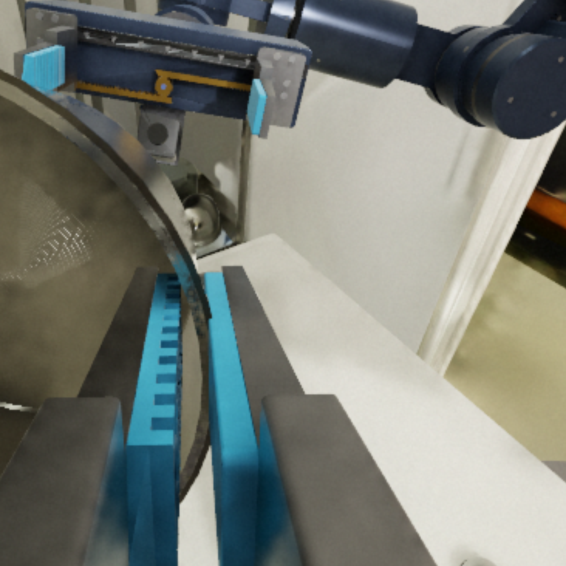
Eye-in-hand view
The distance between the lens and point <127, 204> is 10.8 cm.
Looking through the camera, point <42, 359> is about 11.8 cm away.
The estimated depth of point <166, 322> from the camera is 6.4 cm.
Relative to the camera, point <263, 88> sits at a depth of 22.7 cm.
